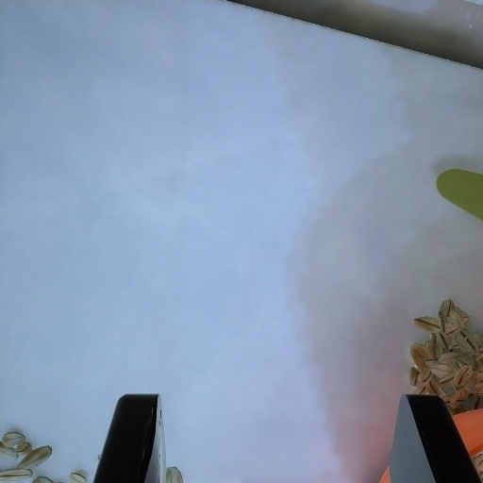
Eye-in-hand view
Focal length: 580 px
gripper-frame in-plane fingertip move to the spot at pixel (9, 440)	Left: 3.6 in; down: 3.2 in.
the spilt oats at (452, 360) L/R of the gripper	Right.
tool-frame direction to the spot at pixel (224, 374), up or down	Down.
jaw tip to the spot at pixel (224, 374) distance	4.5 in.
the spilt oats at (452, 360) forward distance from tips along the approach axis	3.8 in.
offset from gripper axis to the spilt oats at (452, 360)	Right: 2.9 in; down: 2.4 in.
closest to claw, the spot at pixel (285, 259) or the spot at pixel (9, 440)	The spot at pixel (285, 259).
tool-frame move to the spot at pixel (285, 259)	Right: 0.4 in; down: 1.0 in; forward: 4.5 in.
